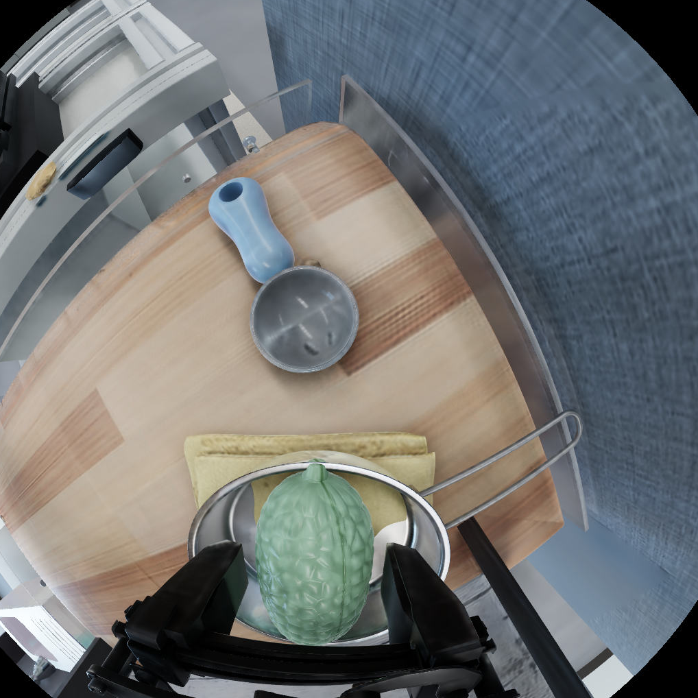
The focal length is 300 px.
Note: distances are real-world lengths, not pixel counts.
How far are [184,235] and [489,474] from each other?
6.94 inches

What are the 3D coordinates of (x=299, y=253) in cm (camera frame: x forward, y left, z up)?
(11.6, 2.0, 3.8)

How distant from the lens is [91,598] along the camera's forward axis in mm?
110

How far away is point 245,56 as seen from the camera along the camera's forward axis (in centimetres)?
59.2

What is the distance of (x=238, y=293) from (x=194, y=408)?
0.05 m

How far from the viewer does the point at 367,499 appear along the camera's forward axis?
11.4 cm

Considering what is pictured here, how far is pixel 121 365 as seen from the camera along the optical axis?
0.11m

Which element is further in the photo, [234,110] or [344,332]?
[234,110]

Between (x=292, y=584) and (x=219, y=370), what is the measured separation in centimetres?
8.5

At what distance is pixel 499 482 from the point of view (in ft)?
0.41

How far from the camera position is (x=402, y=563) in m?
0.08

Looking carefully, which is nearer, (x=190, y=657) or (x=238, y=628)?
(x=190, y=657)

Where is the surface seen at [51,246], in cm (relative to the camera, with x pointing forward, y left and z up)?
(26.5, 42.1, 15.3)

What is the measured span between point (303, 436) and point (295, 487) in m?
0.03

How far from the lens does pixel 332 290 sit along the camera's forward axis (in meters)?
0.11

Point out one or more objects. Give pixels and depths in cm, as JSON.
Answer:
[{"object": "grey scoop", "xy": [295, 308], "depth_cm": 11.3}, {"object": "green bitter gourd", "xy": [310, 576], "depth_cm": 7.0}]

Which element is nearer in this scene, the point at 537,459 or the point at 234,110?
the point at 537,459

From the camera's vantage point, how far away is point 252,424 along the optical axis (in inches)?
4.58
